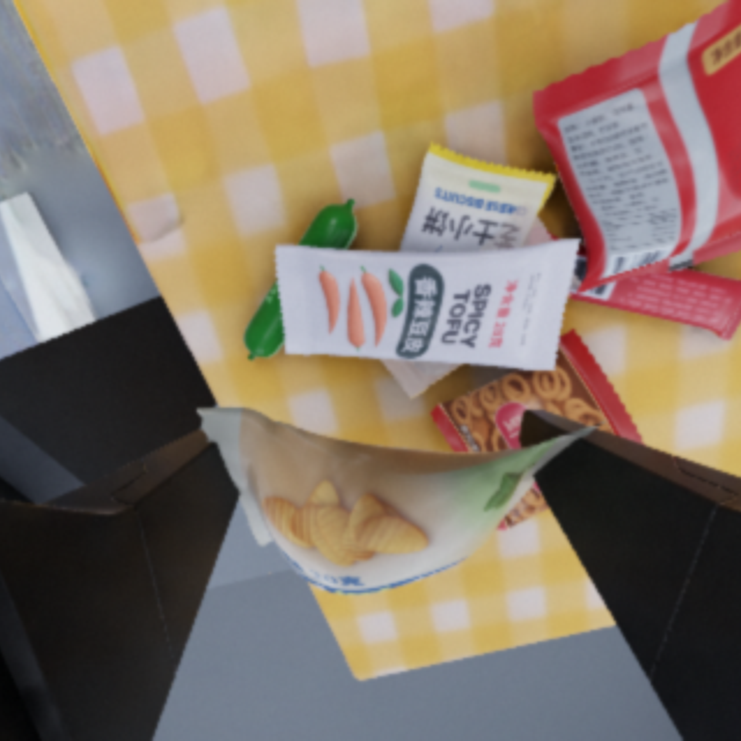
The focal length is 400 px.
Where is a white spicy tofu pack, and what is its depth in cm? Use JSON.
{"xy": [320, 295], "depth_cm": 18.9}
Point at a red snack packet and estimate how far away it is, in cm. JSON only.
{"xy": [705, 304], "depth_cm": 19.8}
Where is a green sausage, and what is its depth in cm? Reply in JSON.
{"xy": [267, 318], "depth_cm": 19.9}
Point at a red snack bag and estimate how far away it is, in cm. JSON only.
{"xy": [679, 197], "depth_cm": 16.3}
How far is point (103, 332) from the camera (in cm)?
37.7
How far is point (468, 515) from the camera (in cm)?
9.3
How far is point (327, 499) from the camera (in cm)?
9.8
